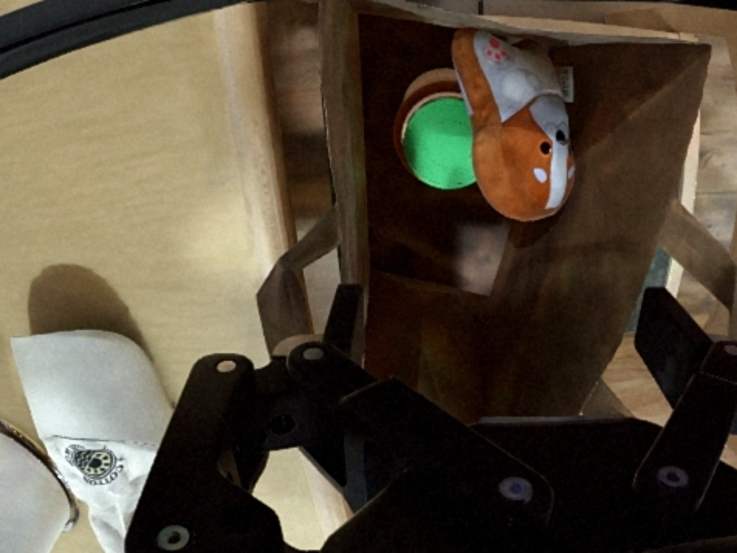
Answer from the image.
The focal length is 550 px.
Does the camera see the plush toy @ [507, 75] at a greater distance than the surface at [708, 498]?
Yes.
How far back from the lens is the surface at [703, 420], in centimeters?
8.4 cm.
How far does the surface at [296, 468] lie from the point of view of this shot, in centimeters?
39.6 cm.
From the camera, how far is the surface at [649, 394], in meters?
1.230 m.
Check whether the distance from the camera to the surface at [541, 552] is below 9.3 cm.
Yes.
